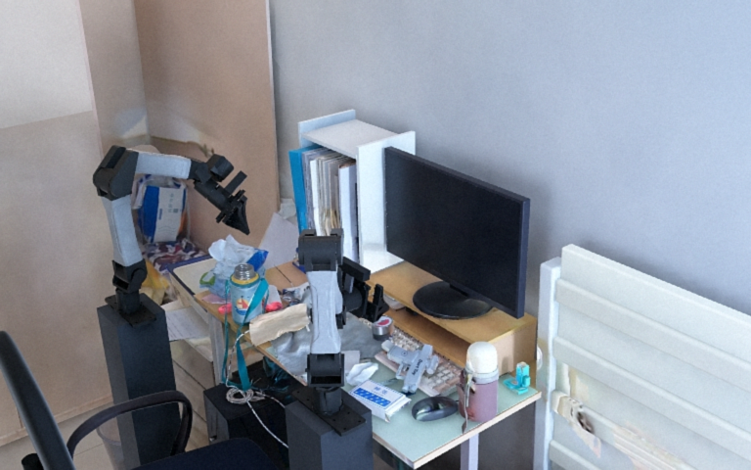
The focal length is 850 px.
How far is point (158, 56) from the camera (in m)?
3.389
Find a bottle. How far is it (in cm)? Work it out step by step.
Pixel: (475, 399)
Opposite edges: (458, 400), (497, 401)
Span in the image = sqrt((497 - 458)^2 + (401 - 400)^2) = 39 px
True span ≈ 9.1 cm
Distance = focal length * true span / span in the image = 850 * 9.1 / 39 = 198.3 cm
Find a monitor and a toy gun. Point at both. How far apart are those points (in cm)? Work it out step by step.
Monitor: pixel (463, 250), depth ≈ 208.3 cm
Toy gun: pixel (417, 362), depth ≈ 207.7 cm
Difference in the image plane ≈ 29.9 cm
Depth difference = 208.3 - 207.7 = 0.6 cm
Straight-line distance = sqrt(difference in the image plane^2 + depth difference^2) = sqrt(29.9^2 + 0.6^2) = 29.9 cm
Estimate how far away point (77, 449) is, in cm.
303.9
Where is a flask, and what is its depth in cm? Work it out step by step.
Pixel: (251, 291)
Opposite edges: (246, 263), (246, 326)
Span in the image = 326 - 263 = 63 px
True span ≈ 17.3 cm
Distance = focal length * true span / span in the image = 850 * 17.3 / 63 = 233.4 cm
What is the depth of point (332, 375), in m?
1.866
